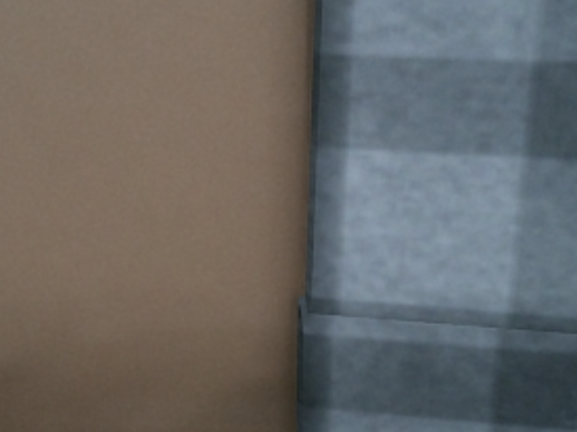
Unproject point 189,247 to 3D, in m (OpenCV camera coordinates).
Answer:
(-0.017, 0.005, 0.151)

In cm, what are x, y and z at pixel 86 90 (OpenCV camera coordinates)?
(-3.4, -2.1, 14.4)

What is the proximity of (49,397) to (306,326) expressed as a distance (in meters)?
0.053

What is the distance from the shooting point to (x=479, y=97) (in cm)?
13.3

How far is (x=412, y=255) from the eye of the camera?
0.142 metres

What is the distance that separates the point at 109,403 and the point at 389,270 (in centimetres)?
6.0

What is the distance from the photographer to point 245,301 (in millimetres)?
154

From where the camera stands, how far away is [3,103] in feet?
0.479

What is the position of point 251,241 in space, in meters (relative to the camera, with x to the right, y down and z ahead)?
(-0.006, 0.004, 0.150)

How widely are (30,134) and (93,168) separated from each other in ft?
0.041

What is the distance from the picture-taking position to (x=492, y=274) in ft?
0.466

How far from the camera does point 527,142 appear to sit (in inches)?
5.29

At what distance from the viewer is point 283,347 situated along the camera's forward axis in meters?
0.156

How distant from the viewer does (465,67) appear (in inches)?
5.18

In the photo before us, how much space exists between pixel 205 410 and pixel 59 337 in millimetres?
30

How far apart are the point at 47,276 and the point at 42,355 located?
0.016m

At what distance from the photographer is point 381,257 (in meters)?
0.143

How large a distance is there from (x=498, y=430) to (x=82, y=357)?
7.4 cm
